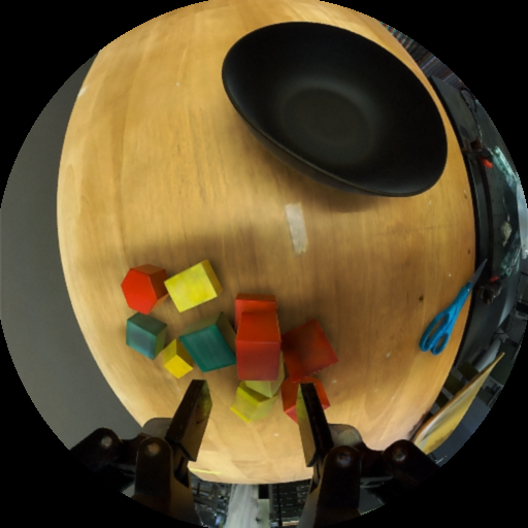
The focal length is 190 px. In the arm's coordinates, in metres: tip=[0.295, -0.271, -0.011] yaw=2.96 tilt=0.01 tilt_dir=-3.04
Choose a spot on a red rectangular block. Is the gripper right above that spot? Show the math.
Red rectangular block: at (253, 334)
Where the gripper would land: (254, 362)
Offset right in the picture ≈ -0.001 m
Offset up in the picture ≈ 0.018 m
Picture right, in the arm's axes = (cos(yaw), sin(yaw)) = (cos(2.96), sin(2.96)) = (-0.984, 0.181)
Picture up, in the arm's axes = (-sin(yaw), cos(yaw)) = (-0.181, -0.984)
Move = offset right * picture right + offset up * picture up = -0.001 * (-0.984, 0.181) + 0.018 * (-0.181, -0.984) = (-0.002, -0.018) m
Target = tip + move = (0.295, -0.271) + (-0.002, -0.018) = (0.293, -0.289) m
Length of the move = sqrt((-0.002)^2 + (-0.018)^2) = 0.018 m
Lined up (within 0.02 m)? 0.018 < 0.02, so yes
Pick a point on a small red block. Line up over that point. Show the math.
Small red block: at (268, 306)
Where the gripper would land: (254, 362)
Offset right in the picture ≈ 0.009 m
Offset up in the picture ≈ 0.023 m
Picture right, in the arm's axes = (cos(yaw), sin(yaw)) = (cos(2.96), sin(2.96)) = (-0.984, 0.181)
Picture up, in the arm's axes = (-sin(yaw), cos(yaw)) = (-0.181, -0.984)
Move = offset right * picture right + offset up * picture up = 0.009 * (-0.984, 0.181) + 0.023 * (-0.181, -0.984) = (-0.013, -0.021) m
Target = tip + move = (0.295, -0.271) + (-0.013, -0.021) = (0.282, -0.292) m
Length of the move = sqrt((-0.013)^2 + (-0.021)^2) = 0.025 m
Already lined up (within 0.02 m)? 0.025 >= 0.02, so no
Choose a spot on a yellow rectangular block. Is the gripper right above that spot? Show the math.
Yellow rectangular block: at (183, 292)
Where the gripper would land: (254, 362)
Offset right in the picture ≈ -0.057 m
Offset up in the picture ≈ 0.034 m
Picture right, in the arm's axes = (cos(yaw), sin(yaw)) = (cos(2.96), sin(2.96)) = (-0.984, 0.181)
Picture up, in the arm's axes = (-sin(yaw), cos(yaw)) = (-0.181, -0.984)
Move = offset right * picture right + offset up * picture up = -0.057 * (-0.984, 0.181) + 0.034 * (-0.181, -0.984) = (0.050, -0.044) m
Target = tip + move = (0.295, -0.271) + (0.050, -0.044) = (0.345, -0.315) m
Length of the move = sqrt(0.050^2 + (-0.044)^2) = 0.067 m
Lined up (within 0.02 m)? 0.067 >= 0.02, so no
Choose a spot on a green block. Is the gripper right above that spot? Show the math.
Green block: at (219, 338)
Where the gripper would land: (254, 362)
Offset right in the picture ≈ -0.029 m
Offset up in the picture ≈ 0.001 m
Picture right, in the arm's axes = (cos(yaw), sin(yaw)) = (cos(2.96), sin(2.96)) = (-0.984, 0.181)
Picture up, in the arm's axes = (-sin(yaw), cos(yaw)) = (-0.181, -0.984)
Move = offset right * picture right + offset up * picture up = -0.029 * (-0.984, 0.181) + 0.001 * (-0.181, -0.984) = (0.028, -0.006) m
Target = tip + move = (0.295, -0.271) + (0.028, -0.006) = (0.323, -0.277) m
Length of the move = sqrt(0.028^2 + (-0.006)^2) = 0.029 m
Lined up (within 0.02 m)? 0.029 >= 0.02, so no
